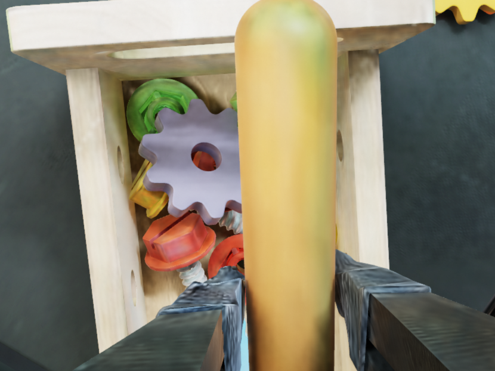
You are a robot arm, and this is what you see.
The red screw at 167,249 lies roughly one hundred forty-two millimetres from the fingertips.
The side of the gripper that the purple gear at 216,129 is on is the left.
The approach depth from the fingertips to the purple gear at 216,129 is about one hundred forty-two millimetres.
